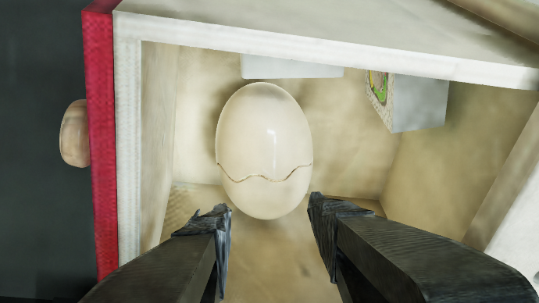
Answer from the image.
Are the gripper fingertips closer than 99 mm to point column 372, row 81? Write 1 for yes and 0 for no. 1
